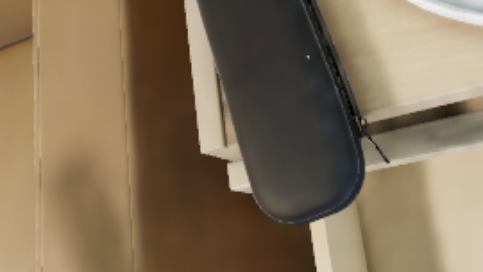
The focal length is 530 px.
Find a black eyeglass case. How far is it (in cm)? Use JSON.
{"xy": [274, 70], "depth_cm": 26.5}
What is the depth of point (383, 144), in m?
0.312
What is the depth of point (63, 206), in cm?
40.8
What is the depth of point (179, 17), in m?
0.491
